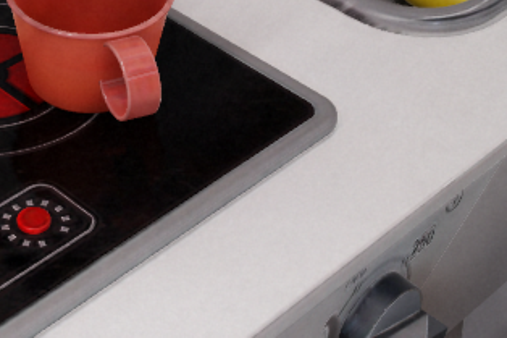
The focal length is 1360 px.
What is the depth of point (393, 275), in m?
0.457
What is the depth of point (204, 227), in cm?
44.0
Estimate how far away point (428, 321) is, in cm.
46.3
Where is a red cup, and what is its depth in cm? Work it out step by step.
Pixel: (112, 42)
Edge pixels: (14, 18), (159, 37)
Size in the image = sqrt((159 - 14)^2 + (37 - 18)^2) = 146 px
Physical size ≈ 5.0 cm
Distance = focal length * physical size / size in the image = 1360 * 5.0 / 146 = 46.6 cm
